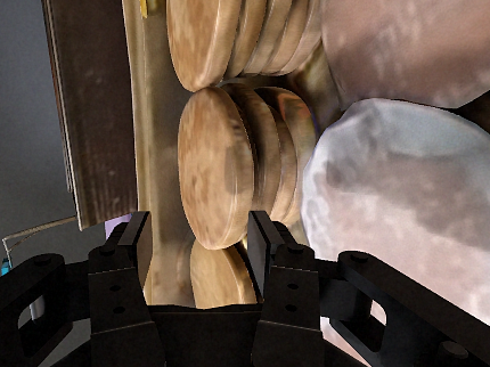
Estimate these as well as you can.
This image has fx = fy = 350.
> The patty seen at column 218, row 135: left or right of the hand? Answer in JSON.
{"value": "right"}
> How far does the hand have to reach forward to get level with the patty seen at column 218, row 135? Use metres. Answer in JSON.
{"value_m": 0.053}
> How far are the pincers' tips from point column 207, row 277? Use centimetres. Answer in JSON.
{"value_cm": 13.9}
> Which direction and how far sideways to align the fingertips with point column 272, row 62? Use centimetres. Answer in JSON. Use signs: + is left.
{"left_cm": -4.3}
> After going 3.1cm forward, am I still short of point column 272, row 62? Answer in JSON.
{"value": true}
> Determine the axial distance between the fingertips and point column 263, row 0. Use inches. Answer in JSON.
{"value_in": 2.2}
